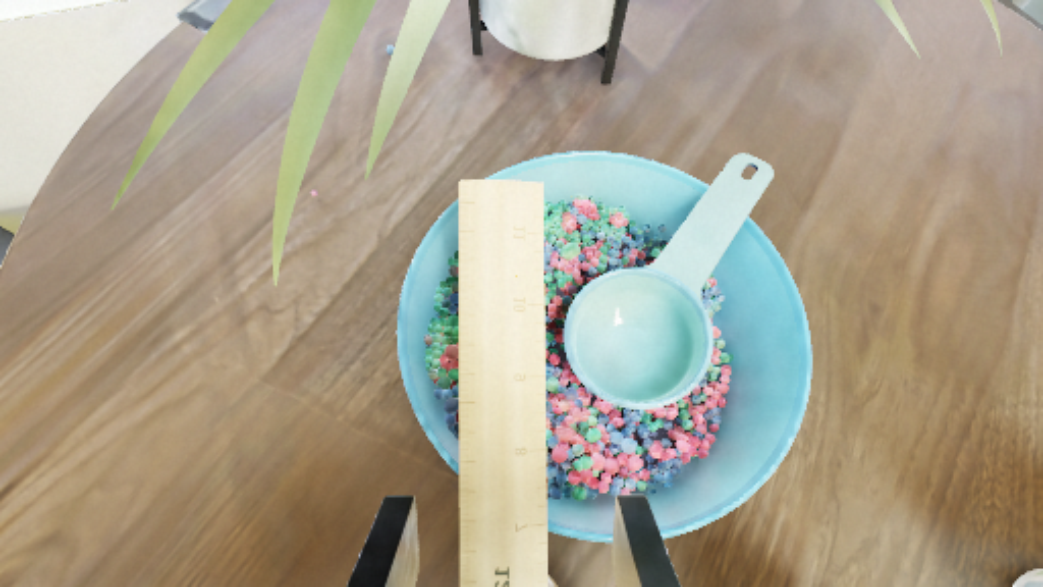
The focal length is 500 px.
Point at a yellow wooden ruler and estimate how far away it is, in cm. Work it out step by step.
Location: (508, 482)
Opposite edges: (458, 383), (545, 382)
Span in pixels = √((545 − 458)² + (383 − 382)²) = 87 px
True span ≈ 3.1 cm
Depth = focal length × true span ÷ span in pixels = 500 × 3.1 ÷ 87 = 17.8 cm
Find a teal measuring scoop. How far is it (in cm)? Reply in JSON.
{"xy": [665, 353], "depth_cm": 23.2}
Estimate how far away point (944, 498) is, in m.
0.247
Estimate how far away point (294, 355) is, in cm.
26.9
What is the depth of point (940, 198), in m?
0.321
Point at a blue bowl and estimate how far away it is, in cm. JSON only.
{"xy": [760, 318], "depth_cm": 23.1}
